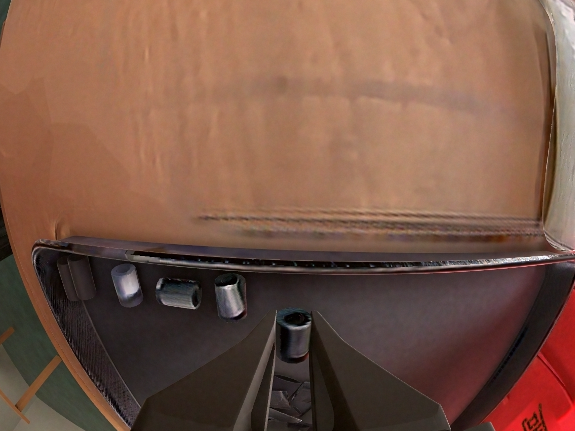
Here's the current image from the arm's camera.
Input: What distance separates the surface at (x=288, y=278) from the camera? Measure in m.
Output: Approx. 0.129 meters.
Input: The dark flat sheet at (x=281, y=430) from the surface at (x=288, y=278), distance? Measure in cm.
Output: Approx. 14.3 centimeters.
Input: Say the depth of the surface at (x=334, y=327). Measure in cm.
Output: Approx. 13.9 centimeters.
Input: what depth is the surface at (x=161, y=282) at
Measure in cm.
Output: Approx. 12.1 centimeters.
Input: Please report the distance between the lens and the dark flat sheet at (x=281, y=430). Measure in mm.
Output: Approx. 154 millimeters.
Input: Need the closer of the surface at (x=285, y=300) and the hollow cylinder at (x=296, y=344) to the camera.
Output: The hollow cylinder at (x=296, y=344).
